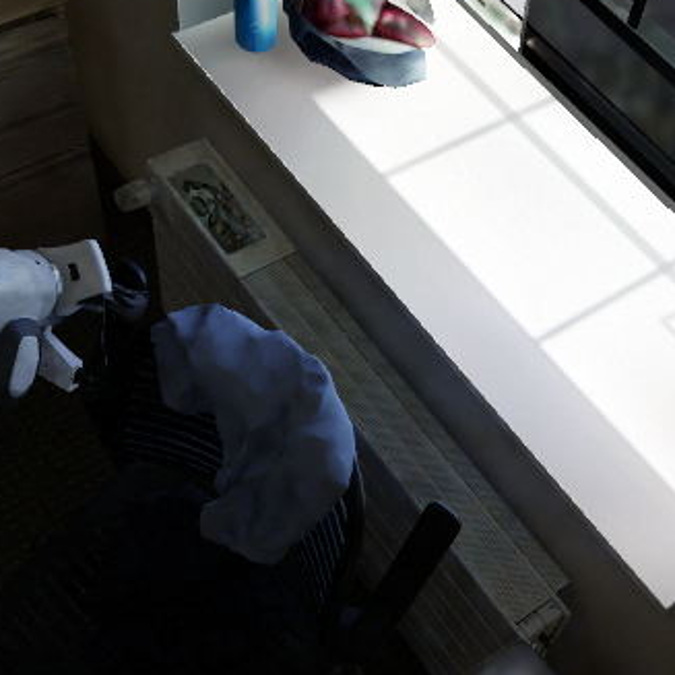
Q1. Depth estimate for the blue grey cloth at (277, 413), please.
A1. about 4.7 feet

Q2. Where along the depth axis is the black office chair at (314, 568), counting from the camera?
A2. about 5.0 feet

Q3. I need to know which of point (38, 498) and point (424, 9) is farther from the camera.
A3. point (38, 498)

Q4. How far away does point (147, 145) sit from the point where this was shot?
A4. about 7.9 feet

